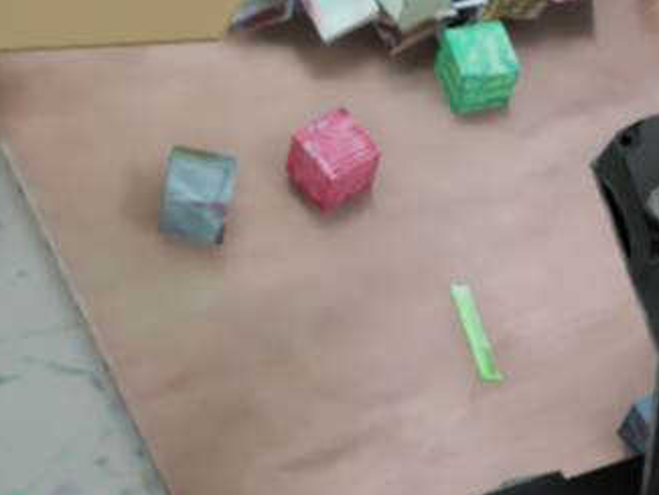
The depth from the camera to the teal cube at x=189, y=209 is 65.6 cm.
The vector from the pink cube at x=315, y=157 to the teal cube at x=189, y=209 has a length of 4.3 cm.
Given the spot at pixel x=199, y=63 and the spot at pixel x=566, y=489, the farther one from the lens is the spot at pixel x=199, y=63.
